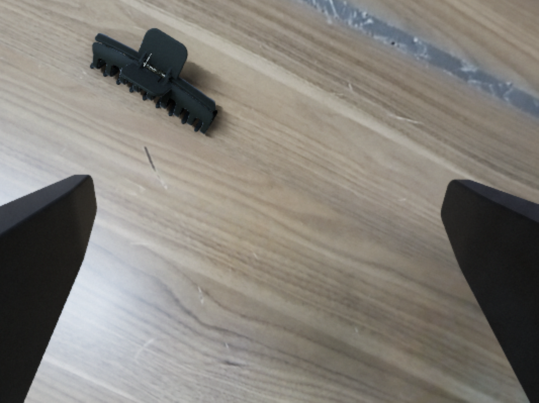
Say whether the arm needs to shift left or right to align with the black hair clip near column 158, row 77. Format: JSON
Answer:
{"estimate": "left"}
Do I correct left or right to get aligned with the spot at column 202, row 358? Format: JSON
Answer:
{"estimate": "left"}
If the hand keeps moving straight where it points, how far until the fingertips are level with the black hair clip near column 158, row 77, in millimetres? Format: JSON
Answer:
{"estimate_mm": 231}
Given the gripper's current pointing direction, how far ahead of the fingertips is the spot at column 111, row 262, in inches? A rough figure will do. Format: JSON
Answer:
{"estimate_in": 7}
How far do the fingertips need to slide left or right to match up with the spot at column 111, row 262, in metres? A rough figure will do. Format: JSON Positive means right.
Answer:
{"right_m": -0.10}
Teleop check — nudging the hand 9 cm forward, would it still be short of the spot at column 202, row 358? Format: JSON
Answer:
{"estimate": true}
